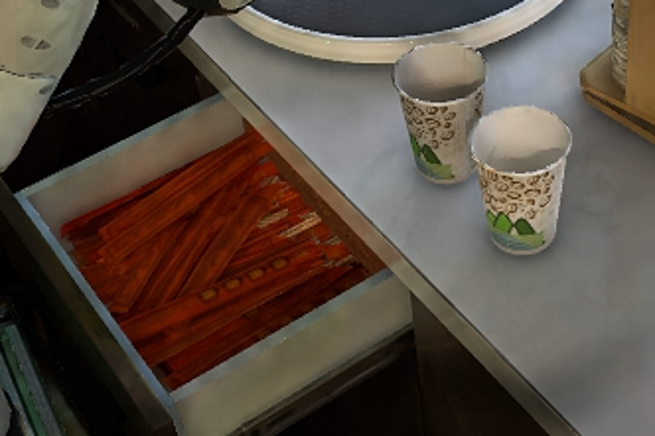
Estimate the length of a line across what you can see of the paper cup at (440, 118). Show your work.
True span: about 13.5 cm
Edges: (440, 41), (440, 182)
Span in the image = 182 - 41 = 141 px
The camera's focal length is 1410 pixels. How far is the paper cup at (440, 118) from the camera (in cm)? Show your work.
Distance = focal length * true span / span in the image = 1410 * 13.5 / 141 = 135.0 cm
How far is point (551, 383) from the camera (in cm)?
116.1
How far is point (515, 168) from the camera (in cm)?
128.7
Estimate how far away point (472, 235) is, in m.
1.291
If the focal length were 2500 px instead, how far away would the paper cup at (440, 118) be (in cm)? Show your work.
Distance = focal length * true span / span in the image = 2500 * 13.5 / 141 = 239.4 cm
